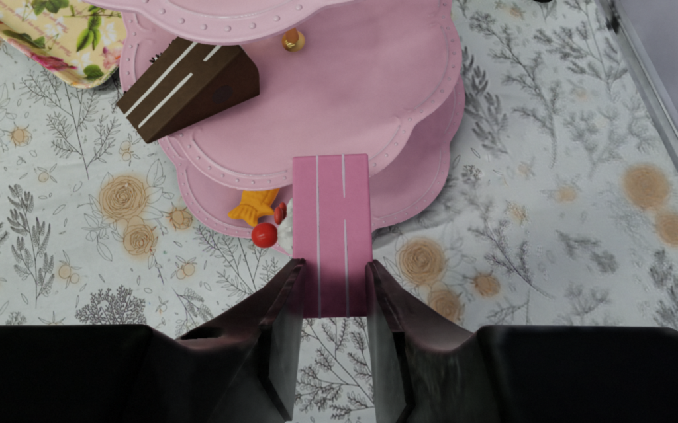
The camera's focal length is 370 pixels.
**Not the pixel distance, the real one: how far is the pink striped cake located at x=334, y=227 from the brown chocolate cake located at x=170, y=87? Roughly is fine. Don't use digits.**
five inches

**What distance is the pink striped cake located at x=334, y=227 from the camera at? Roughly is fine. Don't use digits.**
six inches

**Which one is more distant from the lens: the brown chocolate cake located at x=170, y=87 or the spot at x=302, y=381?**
the spot at x=302, y=381

